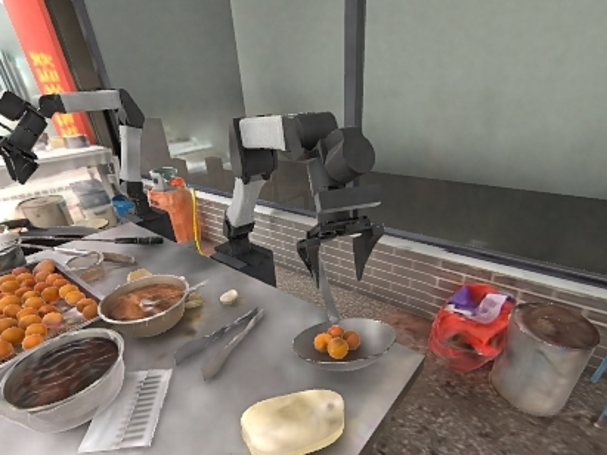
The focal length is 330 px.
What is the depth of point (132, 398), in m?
0.586
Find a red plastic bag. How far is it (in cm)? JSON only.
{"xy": [476, 330], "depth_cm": 147.4}
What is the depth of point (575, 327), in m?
1.335
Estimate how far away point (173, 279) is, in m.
0.800
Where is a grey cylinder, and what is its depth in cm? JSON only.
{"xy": [564, 344], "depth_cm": 125.2}
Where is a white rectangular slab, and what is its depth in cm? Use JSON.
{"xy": [133, 420], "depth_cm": 54.4}
